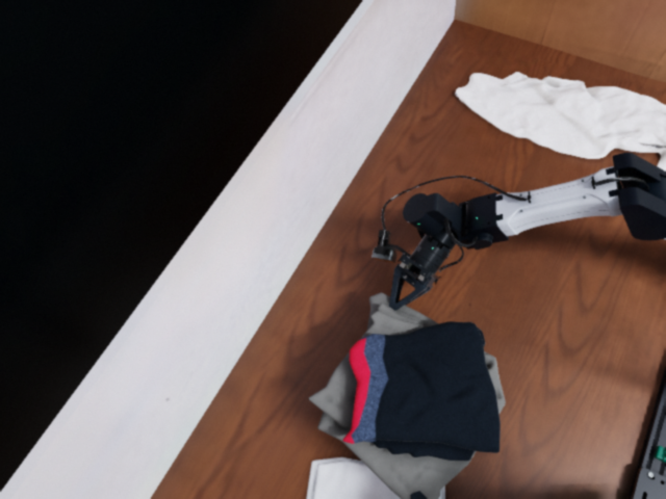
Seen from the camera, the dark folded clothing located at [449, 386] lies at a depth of 0.743 meters.
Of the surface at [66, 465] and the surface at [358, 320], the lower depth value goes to the surface at [66, 465].
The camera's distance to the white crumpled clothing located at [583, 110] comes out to 1.141 meters.
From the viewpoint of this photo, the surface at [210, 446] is 0.923 meters away.
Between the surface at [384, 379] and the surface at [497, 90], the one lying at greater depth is the surface at [497, 90].
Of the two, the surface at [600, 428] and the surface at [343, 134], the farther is the surface at [343, 134].
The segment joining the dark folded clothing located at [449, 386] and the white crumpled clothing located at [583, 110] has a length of 0.804 meters.
